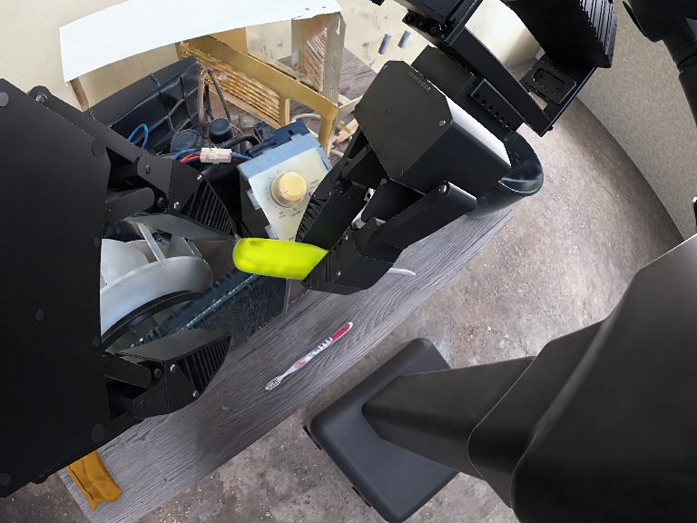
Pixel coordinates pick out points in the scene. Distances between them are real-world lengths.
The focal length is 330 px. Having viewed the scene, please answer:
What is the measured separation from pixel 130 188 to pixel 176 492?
19.86 inches

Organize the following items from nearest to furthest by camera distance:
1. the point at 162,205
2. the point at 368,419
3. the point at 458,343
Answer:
the point at 162,205 < the point at 368,419 < the point at 458,343

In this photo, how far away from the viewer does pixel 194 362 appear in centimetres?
13.1

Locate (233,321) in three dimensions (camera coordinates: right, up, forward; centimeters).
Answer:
(-12.2, -6.4, 33.8)

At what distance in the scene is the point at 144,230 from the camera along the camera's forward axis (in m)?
0.291

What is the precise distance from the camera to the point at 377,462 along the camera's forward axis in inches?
32.94

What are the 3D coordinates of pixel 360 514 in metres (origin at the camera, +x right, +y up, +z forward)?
(0.045, -0.918, 0.973)

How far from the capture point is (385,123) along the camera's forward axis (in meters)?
0.164

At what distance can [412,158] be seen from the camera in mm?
142

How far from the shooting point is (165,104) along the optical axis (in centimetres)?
32.9

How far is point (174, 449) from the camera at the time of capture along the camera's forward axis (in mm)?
405

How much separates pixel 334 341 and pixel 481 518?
1.204 meters

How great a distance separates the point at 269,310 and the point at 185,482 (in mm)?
311

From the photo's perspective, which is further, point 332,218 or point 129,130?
point 129,130

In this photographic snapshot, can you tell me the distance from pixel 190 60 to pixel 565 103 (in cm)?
39.6

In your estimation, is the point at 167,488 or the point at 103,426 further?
the point at 167,488

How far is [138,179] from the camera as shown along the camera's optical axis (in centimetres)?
9.7
